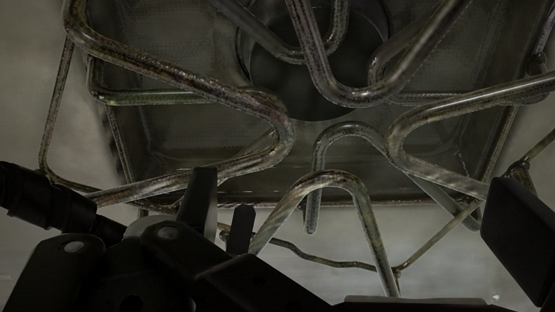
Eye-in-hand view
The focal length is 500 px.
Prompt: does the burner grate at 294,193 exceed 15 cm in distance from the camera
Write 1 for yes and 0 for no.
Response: 1

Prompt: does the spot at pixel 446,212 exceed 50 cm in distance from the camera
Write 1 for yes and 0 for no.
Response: 0

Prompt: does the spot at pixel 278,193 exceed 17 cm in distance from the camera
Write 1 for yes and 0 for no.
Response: 1

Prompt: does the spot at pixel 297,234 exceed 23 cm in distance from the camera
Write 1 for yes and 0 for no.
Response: 1

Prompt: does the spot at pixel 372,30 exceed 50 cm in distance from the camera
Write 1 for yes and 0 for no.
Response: 0

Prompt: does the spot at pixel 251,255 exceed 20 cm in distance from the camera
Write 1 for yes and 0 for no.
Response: 0

